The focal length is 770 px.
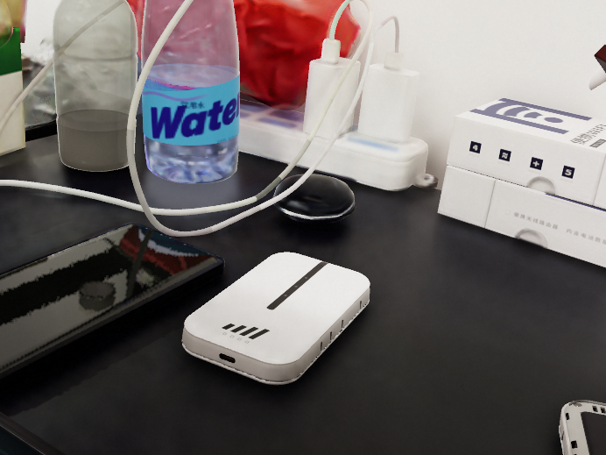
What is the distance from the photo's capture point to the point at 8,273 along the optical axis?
15.86 inches

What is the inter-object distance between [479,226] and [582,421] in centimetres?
23.5

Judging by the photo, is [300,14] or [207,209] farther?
[300,14]

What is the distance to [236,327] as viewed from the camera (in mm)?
363

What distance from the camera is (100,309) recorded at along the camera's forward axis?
380mm

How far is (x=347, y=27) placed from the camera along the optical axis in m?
0.627

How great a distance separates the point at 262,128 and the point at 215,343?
0.305 m

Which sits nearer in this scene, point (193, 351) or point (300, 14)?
point (193, 351)

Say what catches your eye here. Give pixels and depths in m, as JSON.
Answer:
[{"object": "clear plastic bottle", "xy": [104, 43], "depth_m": 0.531}, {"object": "white charging cable", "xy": [179, 16], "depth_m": 0.448}, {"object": "black rectangular slab", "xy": [73, 295], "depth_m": 0.390}, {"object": "white pocket router", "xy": [255, 332], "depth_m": 0.360}, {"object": "white charger", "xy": [384, 91], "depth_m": 0.598}]

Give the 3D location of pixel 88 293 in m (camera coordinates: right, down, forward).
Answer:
(-0.110, 0.034, 0.393)

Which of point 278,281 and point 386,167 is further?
point 386,167

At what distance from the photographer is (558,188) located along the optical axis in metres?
0.506

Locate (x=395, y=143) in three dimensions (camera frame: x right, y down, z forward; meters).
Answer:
(0.073, -0.066, 0.610)

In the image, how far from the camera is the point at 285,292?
0.398 metres

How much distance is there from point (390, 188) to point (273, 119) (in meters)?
0.122

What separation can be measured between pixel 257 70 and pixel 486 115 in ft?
0.652

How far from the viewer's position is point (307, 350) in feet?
1.170

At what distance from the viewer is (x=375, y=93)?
0.603 metres
